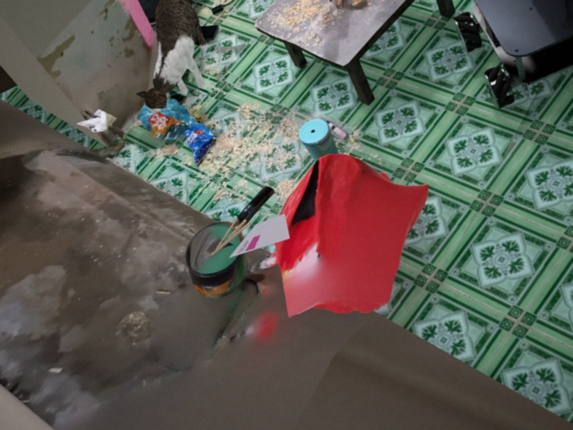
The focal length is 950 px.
1. Depth estimate for the low grey work table at (321, 39), please. Give it in centimetres. Write numbers in words.
three hundred forty-four centimetres
2. In this image, which is closer: the blue snack bag at (204, 139) or the green container at (207, 244)?
the green container
3. depth from camera for the red plastic bag at (342, 251)
Give it in centimetres. Write numbers in words.
two hundred ninety-six centimetres
4. distance from camera to pixel (304, 198) (centimetres)? Write numbers in words.
three hundred eleven centimetres
5. Checking: how far is pixel (227, 224) from my camera right now (centimetres)? Write numbers in words.
three hundred twelve centimetres
6. camera to pixel (513, 50) distance pls
Give it in centimetres. Write numbers in words.
three hundred eleven centimetres
7. Work out how far pixel (304, 198) is from the low grey work table at (321, 39). Give it in centimetres. Write numbers in words.
sixty-six centimetres
8. Depth reading at pixel (327, 135) (centimetres)? Write numbers in words.
three hundred twenty-seven centimetres
